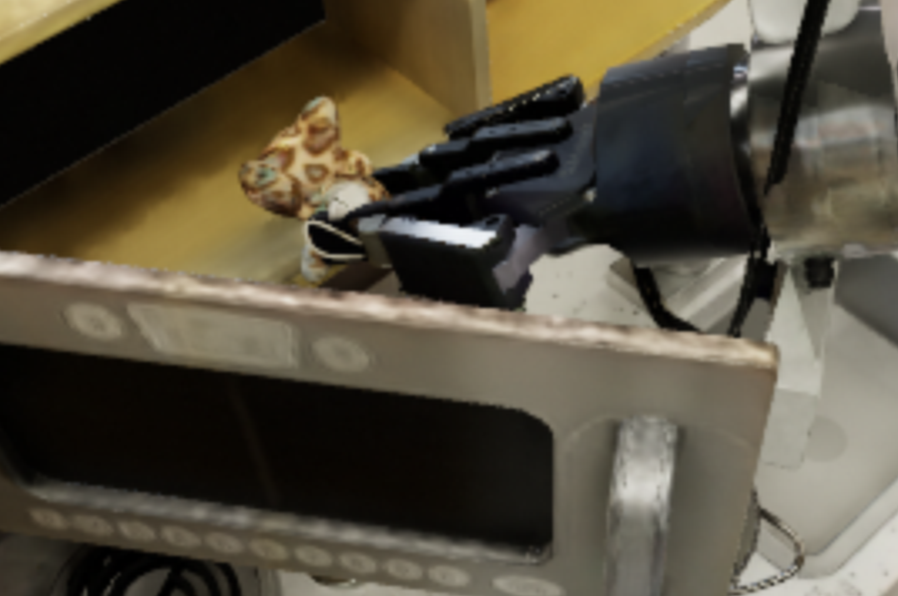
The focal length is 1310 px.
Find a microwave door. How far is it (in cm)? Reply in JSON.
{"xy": [534, 480], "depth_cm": 41.8}
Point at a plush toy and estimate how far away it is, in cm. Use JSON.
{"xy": [313, 159], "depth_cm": 51.1}
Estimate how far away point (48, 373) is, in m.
0.414
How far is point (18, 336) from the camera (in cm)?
38.4
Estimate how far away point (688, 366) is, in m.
0.343
